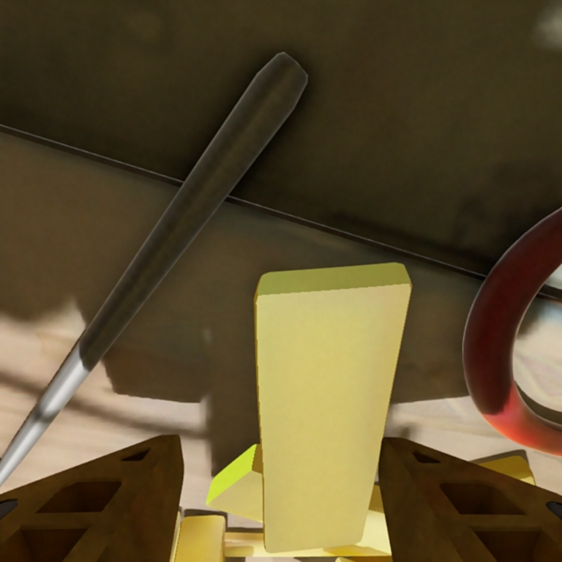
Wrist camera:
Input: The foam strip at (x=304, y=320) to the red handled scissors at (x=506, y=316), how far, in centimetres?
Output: 4.3 centimetres
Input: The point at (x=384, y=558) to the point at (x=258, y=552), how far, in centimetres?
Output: 5.7 centimetres
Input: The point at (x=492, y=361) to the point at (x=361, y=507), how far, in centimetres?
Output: 5.7 centimetres
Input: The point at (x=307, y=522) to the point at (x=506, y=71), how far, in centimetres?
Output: 12.1 centimetres
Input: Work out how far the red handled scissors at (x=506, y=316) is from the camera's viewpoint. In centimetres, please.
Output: 7.5 centimetres
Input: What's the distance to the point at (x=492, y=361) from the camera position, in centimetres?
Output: 8.2 centimetres
